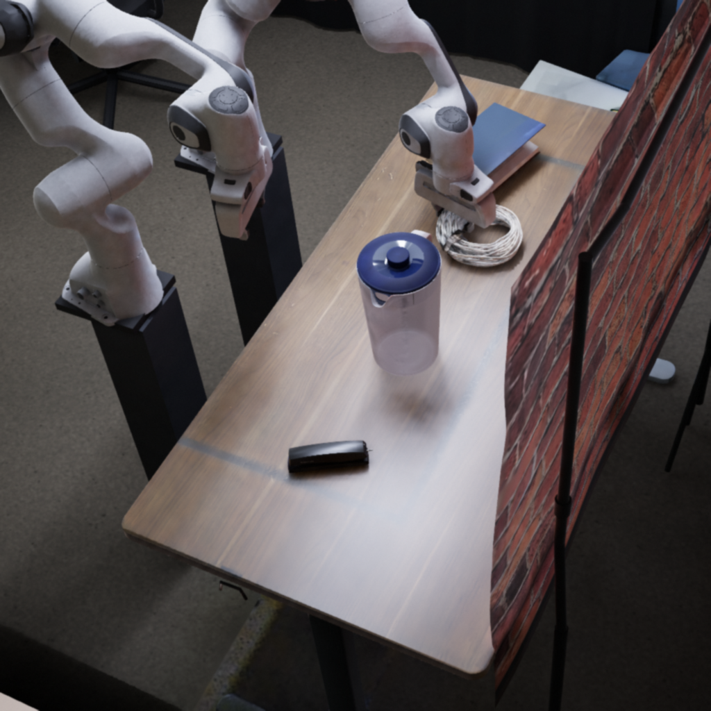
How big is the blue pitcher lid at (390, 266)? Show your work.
Actual span: about 15.8 cm
Edges: (362, 281), (434, 245)
Span in pixels = sqrt((434 - 362)^2 + (281 - 245)^2) = 80 px
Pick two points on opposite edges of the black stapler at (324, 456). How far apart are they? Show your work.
Actual span: about 15.4 cm
Edges: (287, 460), (368, 452)
Span in pixels = sqrt((368 - 287)^2 + (460 - 452)^2) = 81 px
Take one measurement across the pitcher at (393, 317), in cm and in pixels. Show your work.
Actual span: about 14.4 cm
Edges: (366, 322), (440, 311)
Span in pixels = sqrt((440 - 366)^2 + (322 - 311)^2) = 75 px
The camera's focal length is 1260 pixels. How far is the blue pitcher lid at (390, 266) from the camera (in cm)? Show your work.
Distance from the camera = focal length * actual span / span in pixels = 1260 * 15.8 / 80 = 248.8 cm
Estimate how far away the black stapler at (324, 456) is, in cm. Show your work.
Distance from the camera = focal length * actual span / span in pixels = 1260 * 15.4 / 81 = 239.6 cm
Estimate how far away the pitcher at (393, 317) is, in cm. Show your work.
Distance from the camera = focal length * actual span / span in pixels = 1260 * 14.4 / 75 = 241.9 cm
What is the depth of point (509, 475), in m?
1.79
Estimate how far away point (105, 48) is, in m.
2.27
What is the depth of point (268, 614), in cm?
319.2
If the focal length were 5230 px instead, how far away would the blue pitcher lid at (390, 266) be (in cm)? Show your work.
Distance from the camera = focal length * actual span / span in pixels = 5230 * 15.8 / 80 = 1032.9 cm
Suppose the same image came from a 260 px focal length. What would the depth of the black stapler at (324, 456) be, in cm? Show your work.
Distance from the camera = focal length * actual span / span in pixels = 260 * 15.4 / 81 = 49.4 cm
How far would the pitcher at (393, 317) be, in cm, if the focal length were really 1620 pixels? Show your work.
Distance from the camera = focal length * actual span / span in pixels = 1620 * 14.4 / 75 = 311.0 cm
